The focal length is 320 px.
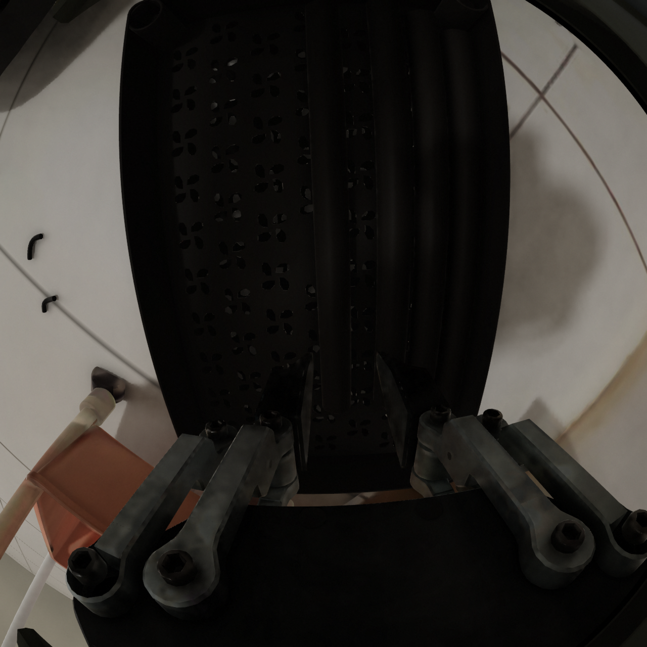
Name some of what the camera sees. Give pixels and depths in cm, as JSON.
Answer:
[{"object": "black tray", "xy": [176, 326], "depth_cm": 18.9}]

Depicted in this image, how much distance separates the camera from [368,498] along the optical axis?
29.1 centimetres

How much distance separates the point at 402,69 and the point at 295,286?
137mm

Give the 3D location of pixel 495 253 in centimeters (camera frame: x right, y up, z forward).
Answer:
(9.0, 3.7, 14.7)

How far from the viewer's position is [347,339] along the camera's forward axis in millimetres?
178

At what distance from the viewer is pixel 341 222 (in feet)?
0.501

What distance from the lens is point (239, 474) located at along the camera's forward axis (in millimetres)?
48

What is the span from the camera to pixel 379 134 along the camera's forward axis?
0.138 m

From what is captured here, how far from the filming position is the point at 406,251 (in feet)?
0.518

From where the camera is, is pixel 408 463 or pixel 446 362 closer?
pixel 408 463

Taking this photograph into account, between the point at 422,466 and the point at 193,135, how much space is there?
23.1 cm

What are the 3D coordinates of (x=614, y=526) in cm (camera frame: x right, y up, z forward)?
(4.6, -3.2, 2.7)

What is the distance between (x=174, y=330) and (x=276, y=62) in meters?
0.174

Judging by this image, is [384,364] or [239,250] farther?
[239,250]

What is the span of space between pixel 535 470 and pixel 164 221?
0.204 m

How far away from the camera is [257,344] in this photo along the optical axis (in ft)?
0.648

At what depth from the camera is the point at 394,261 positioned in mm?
158

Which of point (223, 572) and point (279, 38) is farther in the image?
point (279, 38)
